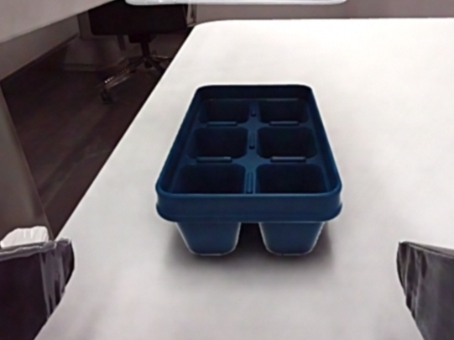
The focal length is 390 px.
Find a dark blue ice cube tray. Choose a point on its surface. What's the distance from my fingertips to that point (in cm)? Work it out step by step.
Where the fingertips would meet: pixel (234, 262), depth ≈ 10.4 cm
Dark blue ice cube tray: pixel (270, 128), depth ≈ 18.7 cm
Ahead = object depth - fingertip depth = 18.7 - 10.4 = 8.3 cm
Right of the fingertips ≈ 1.2 cm
Down from the fingertips ≈ -5.0 cm
Distance = √(ahead² + right² + down²) = √(8.3² + 1.2² + (-5.0)²) = 9.8 cm
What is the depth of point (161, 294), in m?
0.133
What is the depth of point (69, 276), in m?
0.102
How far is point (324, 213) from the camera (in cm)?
12.6
